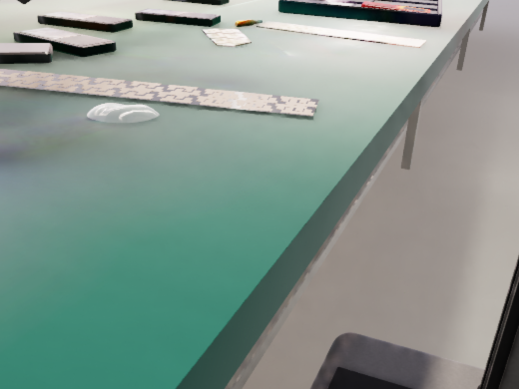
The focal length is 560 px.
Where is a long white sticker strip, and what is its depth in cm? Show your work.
Pixel: (268, 25)
Opposite edges: (260, 23), (423, 44)
Size in pixels = sqrt((423 - 260)**2 + (44 - 23)**2) = 164 px
Real size ~ 26.2 cm
Distance = focal length * real size / size in pixels = 560 * 26.2 / 164 = 89.5 cm
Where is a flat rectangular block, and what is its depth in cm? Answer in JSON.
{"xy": [65, 40], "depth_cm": 65.2}
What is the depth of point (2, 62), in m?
0.584
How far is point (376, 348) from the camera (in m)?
1.083
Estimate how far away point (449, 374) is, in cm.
103.1
